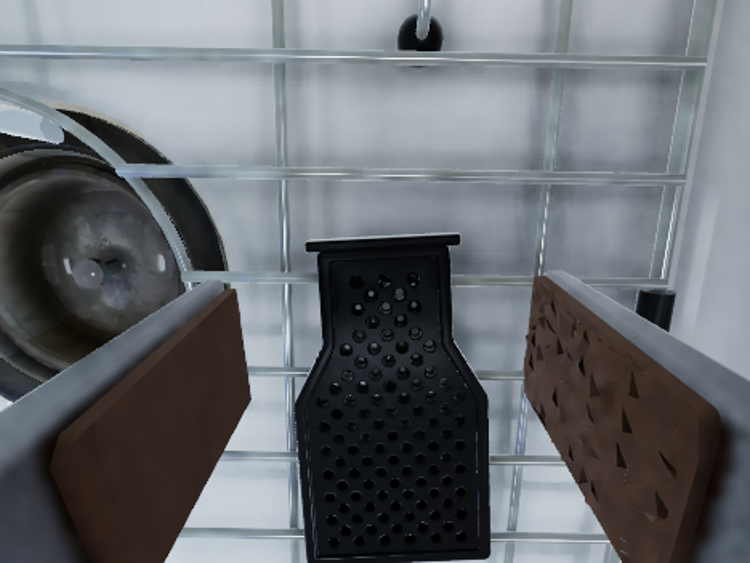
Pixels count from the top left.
The maximum extent of the black perforated plate is roughly 9.2 cm.
The real width of the black perforated plate is roughly 5.1 cm.
The image puts the stainless sink grid at a depth of 12.1 cm.
